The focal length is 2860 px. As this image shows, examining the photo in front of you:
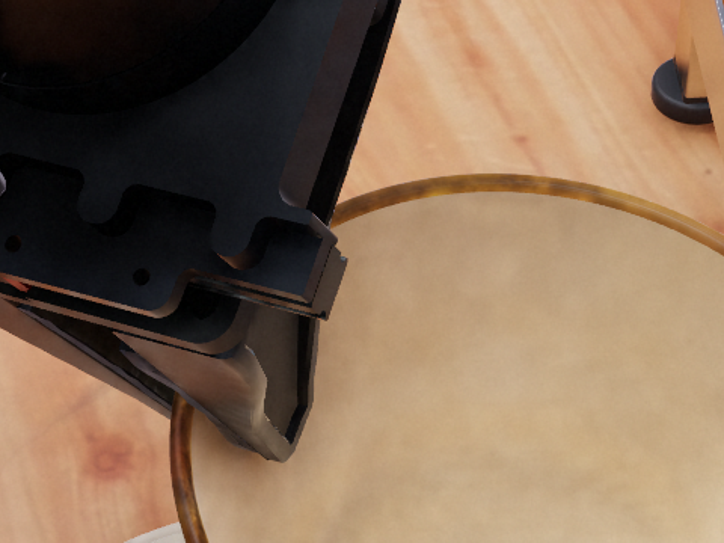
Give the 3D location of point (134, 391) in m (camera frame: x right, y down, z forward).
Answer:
(-0.035, 0.019, 0.443)

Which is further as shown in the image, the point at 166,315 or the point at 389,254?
the point at 389,254

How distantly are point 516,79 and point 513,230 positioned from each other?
12.67 inches

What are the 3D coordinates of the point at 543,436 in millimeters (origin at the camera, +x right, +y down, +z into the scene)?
(31, 28, 493)

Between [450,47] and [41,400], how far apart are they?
0.174 meters

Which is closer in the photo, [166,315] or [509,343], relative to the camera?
[166,315]

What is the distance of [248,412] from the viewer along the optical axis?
0.422 m

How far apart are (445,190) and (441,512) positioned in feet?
0.195

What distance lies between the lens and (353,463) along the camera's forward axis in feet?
1.592

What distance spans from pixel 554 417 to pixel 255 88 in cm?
13.7

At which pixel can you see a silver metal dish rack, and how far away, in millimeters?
(702,91), 770 millimeters

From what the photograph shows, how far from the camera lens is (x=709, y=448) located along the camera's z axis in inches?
18.87

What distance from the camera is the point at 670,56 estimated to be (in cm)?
80.0

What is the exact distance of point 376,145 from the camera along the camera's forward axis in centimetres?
77.2

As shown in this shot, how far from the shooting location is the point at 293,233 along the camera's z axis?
37.0cm

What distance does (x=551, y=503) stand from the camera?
19.45 inches

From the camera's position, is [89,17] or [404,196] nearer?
[89,17]

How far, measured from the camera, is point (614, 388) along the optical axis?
48.6 cm
